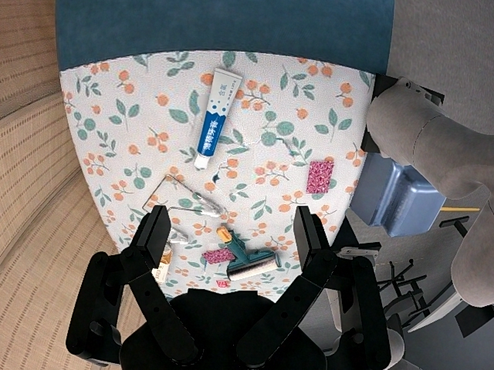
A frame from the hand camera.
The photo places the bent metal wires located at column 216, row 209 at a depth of 20.5 in.
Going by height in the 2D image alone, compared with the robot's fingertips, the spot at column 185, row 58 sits higher.
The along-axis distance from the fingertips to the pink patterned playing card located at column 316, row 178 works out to 11.5 in.
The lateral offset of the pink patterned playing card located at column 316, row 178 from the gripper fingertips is 6.7 in right.
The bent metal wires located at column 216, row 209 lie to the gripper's left.
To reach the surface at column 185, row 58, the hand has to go left.
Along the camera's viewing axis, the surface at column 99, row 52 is 12.2 in out.
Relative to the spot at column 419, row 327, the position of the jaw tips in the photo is higher.
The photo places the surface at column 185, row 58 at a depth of 13.3 in.
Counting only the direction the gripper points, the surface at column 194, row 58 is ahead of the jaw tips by 11.7 in.
